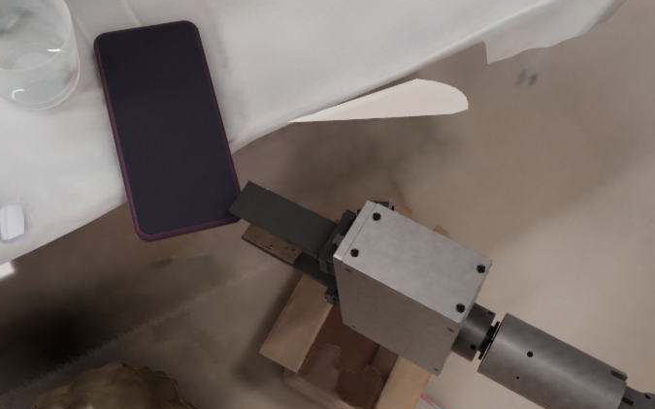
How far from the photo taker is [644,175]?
3.948ft

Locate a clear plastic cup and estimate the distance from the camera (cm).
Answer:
(32, 64), 50.5 cm

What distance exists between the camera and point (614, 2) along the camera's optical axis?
73.1 centimetres

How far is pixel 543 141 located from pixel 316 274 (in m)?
0.78

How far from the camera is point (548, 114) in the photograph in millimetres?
1193

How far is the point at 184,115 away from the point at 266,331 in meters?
0.53

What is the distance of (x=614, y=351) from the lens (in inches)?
43.39

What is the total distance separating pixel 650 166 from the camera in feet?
3.98

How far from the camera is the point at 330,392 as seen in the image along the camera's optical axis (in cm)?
84.7

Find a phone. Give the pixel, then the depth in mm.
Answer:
(165, 88), 519 mm

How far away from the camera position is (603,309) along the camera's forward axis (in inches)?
43.98

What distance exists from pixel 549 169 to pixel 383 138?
290 millimetres

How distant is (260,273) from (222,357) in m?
0.13

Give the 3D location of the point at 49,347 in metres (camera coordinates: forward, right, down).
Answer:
(0.920, -0.371, 0.191)

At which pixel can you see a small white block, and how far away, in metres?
[16,223], 0.478 metres

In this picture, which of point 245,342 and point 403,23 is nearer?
point 403,23

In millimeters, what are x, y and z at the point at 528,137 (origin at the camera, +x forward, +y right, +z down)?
(1172, 338, -114)

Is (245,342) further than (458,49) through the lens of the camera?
Yes

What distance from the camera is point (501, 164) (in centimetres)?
114.7
